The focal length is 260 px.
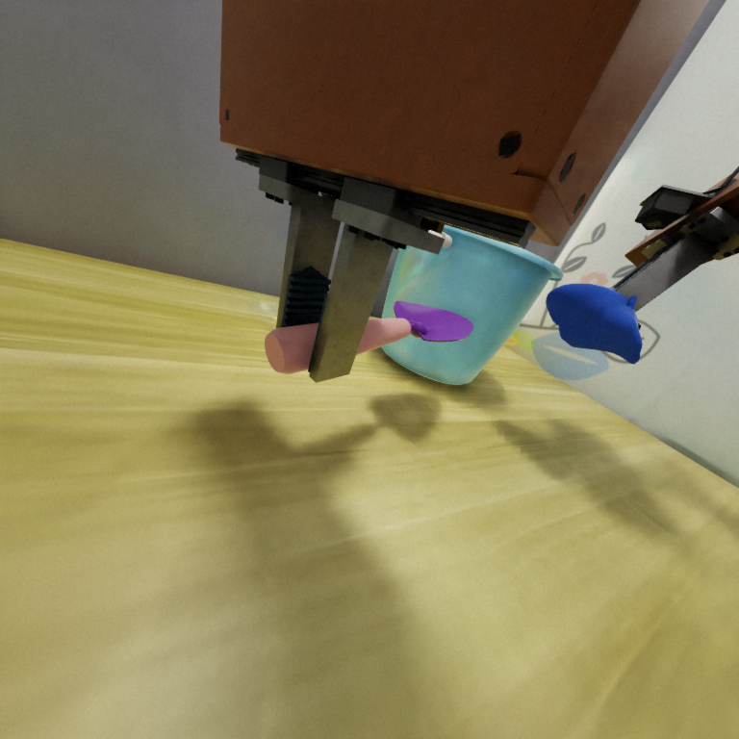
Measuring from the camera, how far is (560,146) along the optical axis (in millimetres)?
48

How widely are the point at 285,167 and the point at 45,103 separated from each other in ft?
1.262

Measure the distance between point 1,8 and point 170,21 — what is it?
13.2 cm

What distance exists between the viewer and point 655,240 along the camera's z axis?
0.845 feet

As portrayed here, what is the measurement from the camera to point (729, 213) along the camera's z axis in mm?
197

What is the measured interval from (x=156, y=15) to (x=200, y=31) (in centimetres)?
3.8

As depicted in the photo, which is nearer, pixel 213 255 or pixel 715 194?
pixel 715 194

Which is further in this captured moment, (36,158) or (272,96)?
(36,158)

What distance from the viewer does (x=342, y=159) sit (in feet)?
0.270

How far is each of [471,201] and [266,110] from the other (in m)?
0.098

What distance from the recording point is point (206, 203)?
1.164 feet

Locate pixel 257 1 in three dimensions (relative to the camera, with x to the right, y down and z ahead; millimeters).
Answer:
(-41, -133, 96)

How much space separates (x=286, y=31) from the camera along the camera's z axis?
0.292 feet

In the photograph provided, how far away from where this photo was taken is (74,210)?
1.030ft

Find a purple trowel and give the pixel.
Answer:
(434, 326)

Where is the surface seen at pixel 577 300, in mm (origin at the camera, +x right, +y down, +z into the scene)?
(184, -61, 234)

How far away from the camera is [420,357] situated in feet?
1.139

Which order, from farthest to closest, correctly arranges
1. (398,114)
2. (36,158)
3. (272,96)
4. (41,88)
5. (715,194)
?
(36,158), (41,88), (715,194), (272,96), (398,114)
